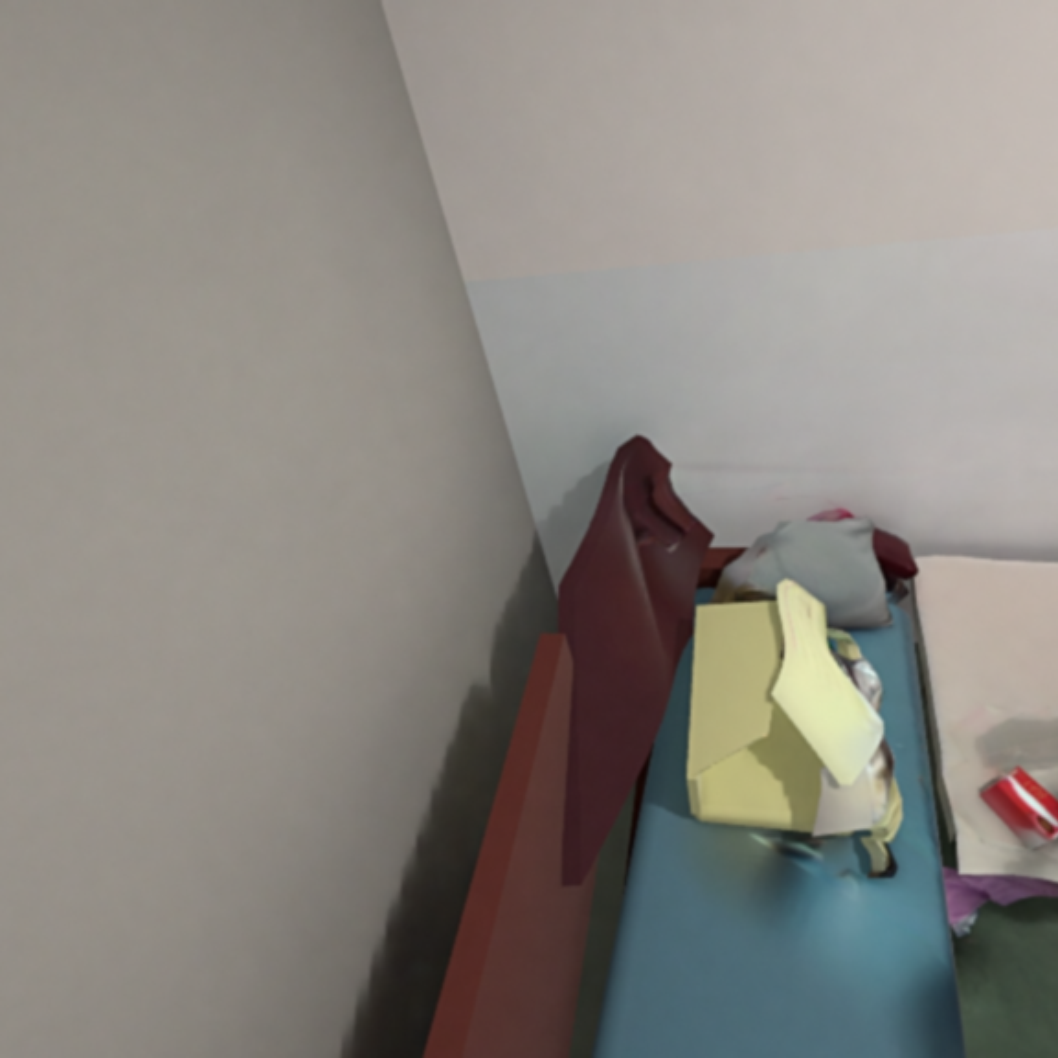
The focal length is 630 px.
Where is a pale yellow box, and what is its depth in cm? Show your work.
Location: (750, 755)
Endpoints: (792, 830), (805, 589)
Span in the image = √((805 - 792)² + (830 - 589)²) = 241 px
Physical span ≈ 52.5 cm
Depth = focal length × physical span / span in the image = 630 × 52.5 / 241 = 137.2 cm
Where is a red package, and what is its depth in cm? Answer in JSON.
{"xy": [1029, 820], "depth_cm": 124.0}
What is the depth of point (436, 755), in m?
1.467
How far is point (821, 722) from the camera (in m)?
1.261
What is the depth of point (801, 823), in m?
1.330
